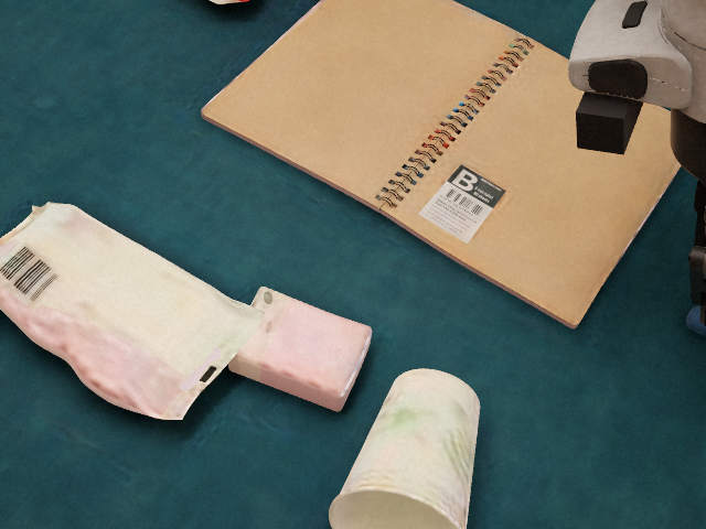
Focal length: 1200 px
* **more remote of point column 154, row 33 and the white paper cup seen at column 434, row 468:** point column 154, row 33
* **the small pink block seen at column 316, row 371 z-depth (millimetres):** 695
* **range to point column 220, row 298 (millimetres):** 719
* **depth at point column 46, row 214 (millimetres):** 745
